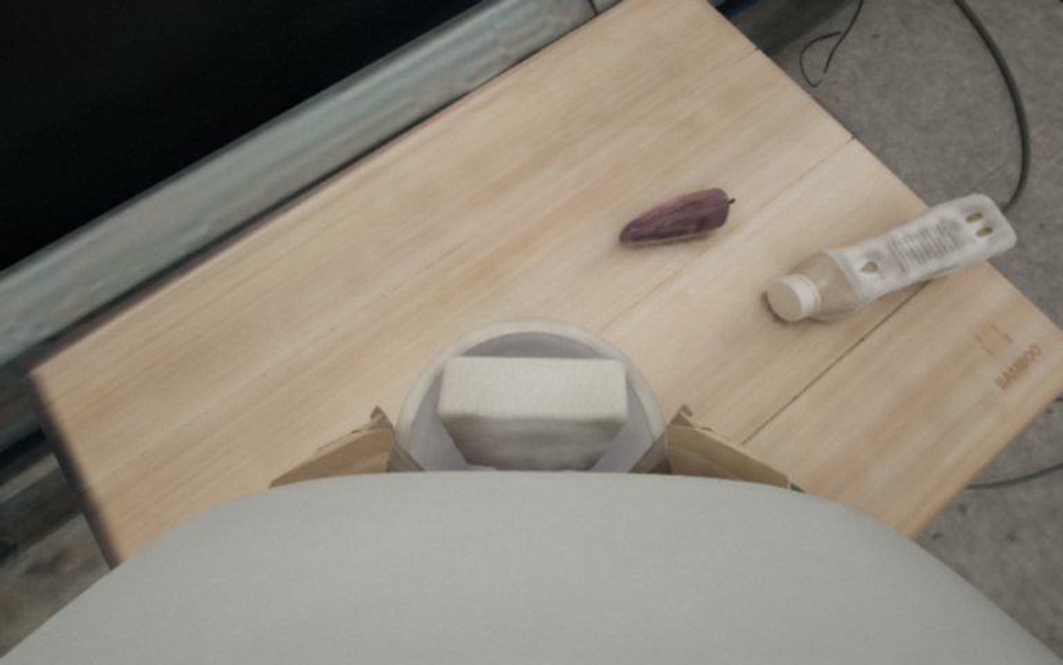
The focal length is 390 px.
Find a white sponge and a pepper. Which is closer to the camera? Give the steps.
White sponge: pixel (530, 408), depth ~ 13.8 cm
Pepper: pixel (702, 216), depth ~ 35.9 cm
Depths: 13.8 < 35.9
Answer: white sponge
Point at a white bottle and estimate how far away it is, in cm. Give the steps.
Location: (858, 276)
Edges: (891, 228), (913, 283)
Size in the image = sqrt((913 - 891)**2 + (283 - 228)**2) = 59 px
Actual size ~ 5.1 cm
Depth = focal length * actual size / size in the image = 390 * 5.1 / 59 = 33.7 cm
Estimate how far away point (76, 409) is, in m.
0.350
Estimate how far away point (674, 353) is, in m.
0.363
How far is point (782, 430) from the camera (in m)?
0.348
